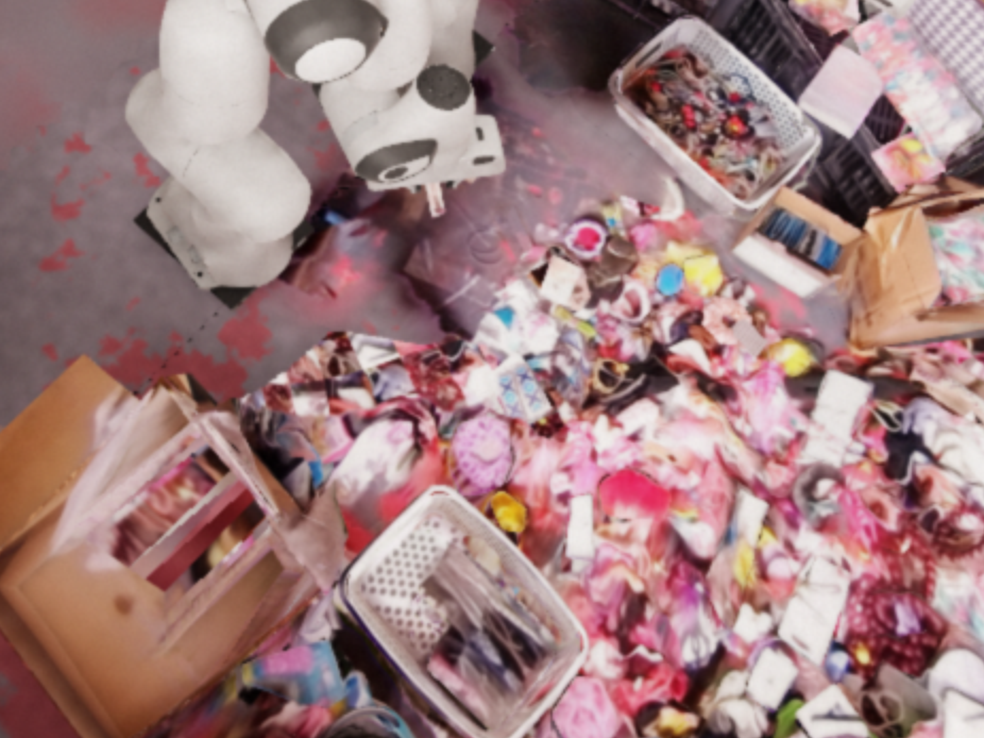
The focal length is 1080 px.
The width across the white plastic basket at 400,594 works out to 0.21 m.
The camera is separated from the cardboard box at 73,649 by 1.39 m.
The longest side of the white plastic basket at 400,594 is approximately 0.31 m.
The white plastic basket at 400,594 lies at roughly 1.46 m from the camera.
